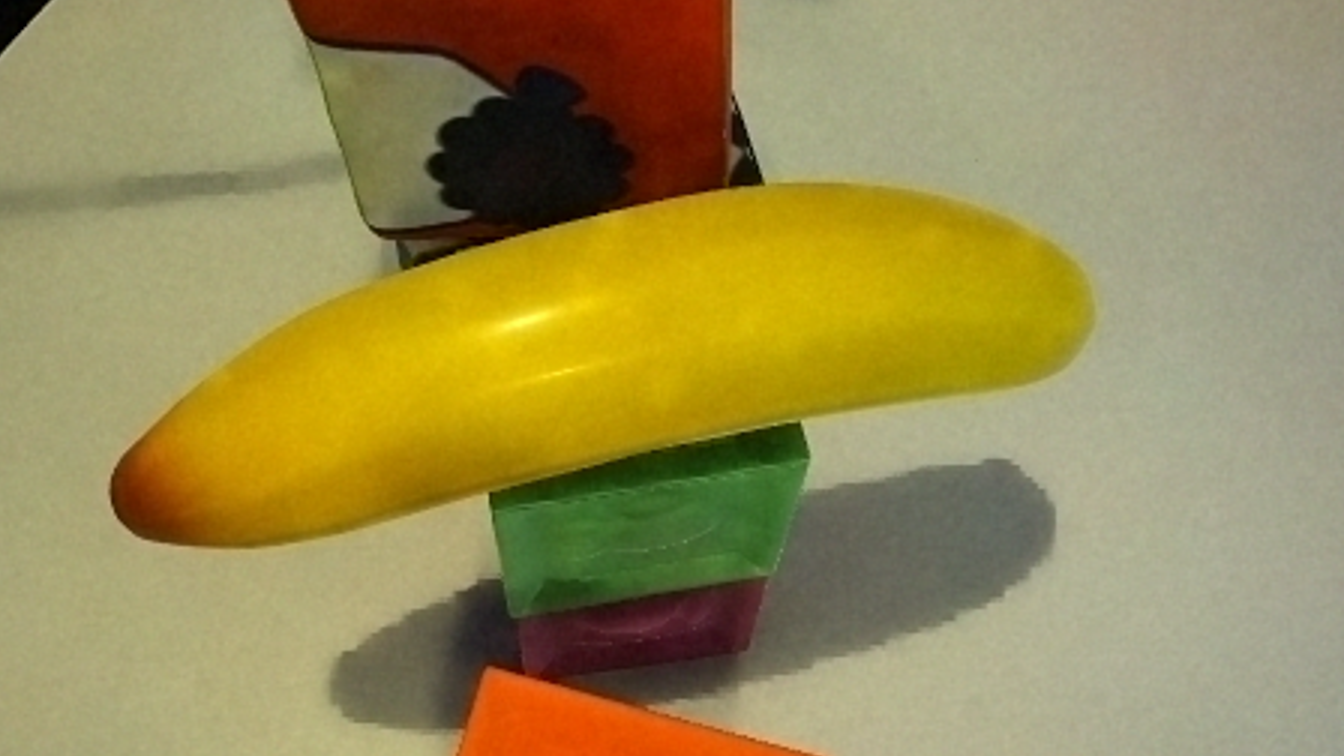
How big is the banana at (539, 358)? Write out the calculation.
True size ~ 15.2 cm
Edges: (129, 447), (1058, 247)
Size in the image = sqrt((1058 - 129)**2 + (447 - 247)**2) = 950 px
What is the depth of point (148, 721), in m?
0.288
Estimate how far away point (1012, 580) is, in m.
0.303
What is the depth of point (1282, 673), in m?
0.289
